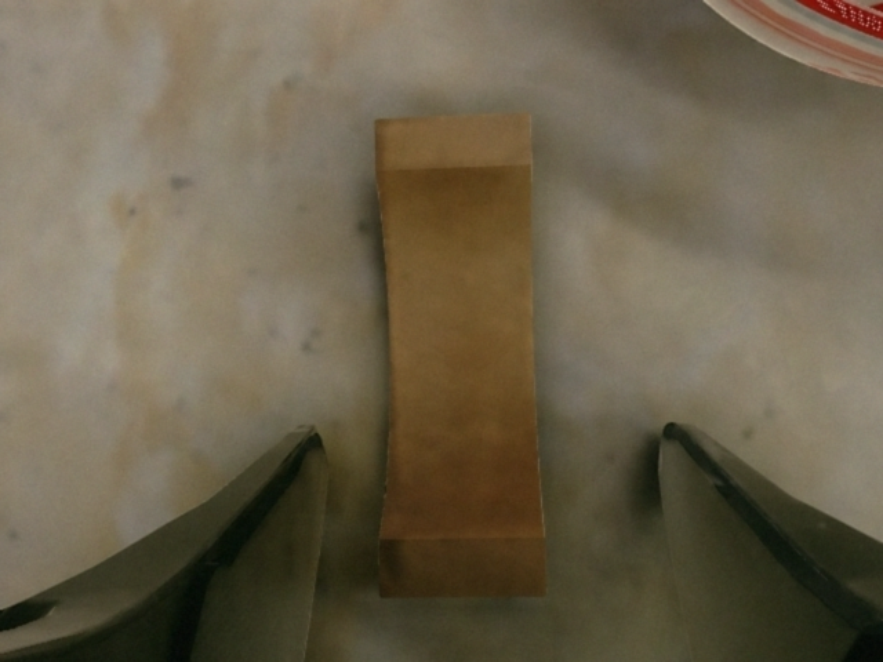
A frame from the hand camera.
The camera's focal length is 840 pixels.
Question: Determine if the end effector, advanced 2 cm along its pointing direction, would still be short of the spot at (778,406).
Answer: No.

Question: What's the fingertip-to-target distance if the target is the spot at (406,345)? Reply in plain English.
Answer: About 2.1 cm straight-line.

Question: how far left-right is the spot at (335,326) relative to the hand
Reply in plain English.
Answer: From here, 2.9 cm to the left.

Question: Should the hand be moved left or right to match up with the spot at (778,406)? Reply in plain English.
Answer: From what I can see, right.

